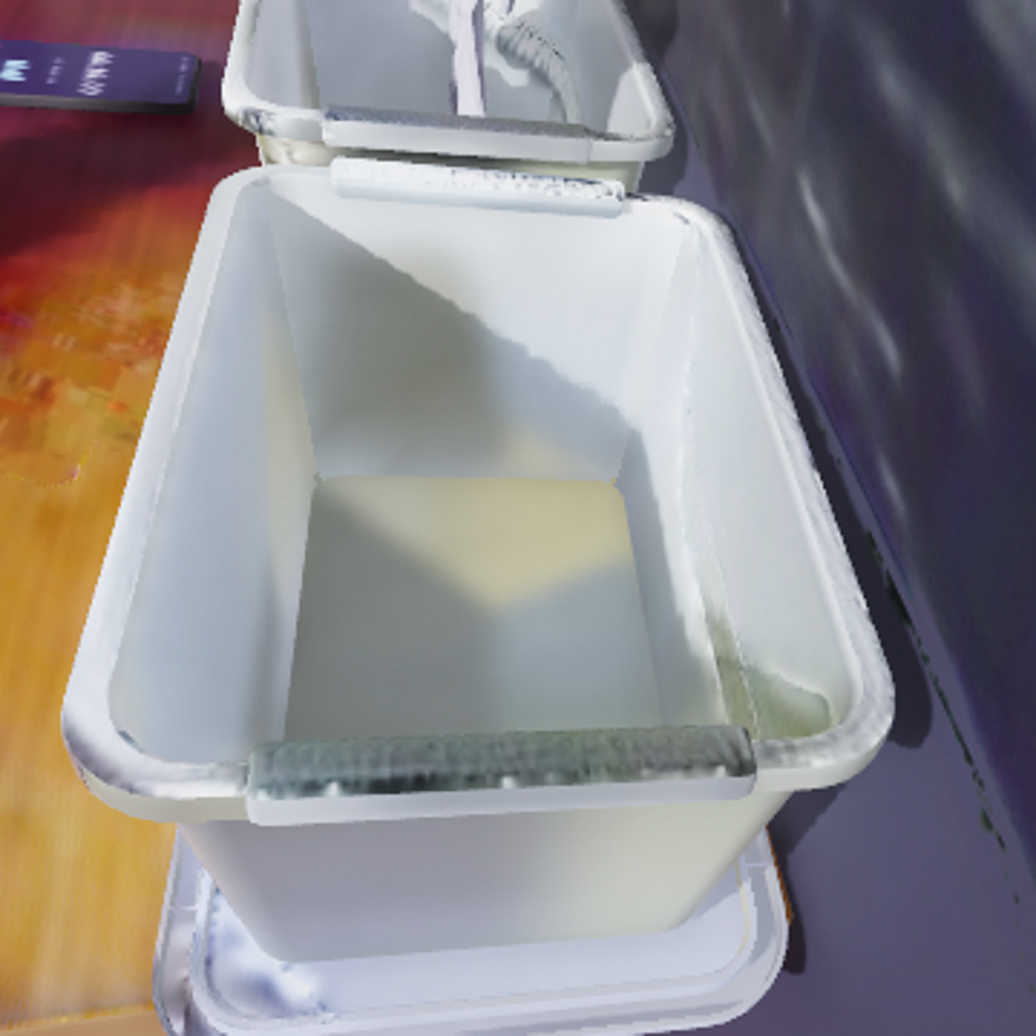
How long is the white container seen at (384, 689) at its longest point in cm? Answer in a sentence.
I'd say 24.3 centimeters.
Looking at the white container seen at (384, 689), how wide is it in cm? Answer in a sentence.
I'd put it at 16.8 centimeters.
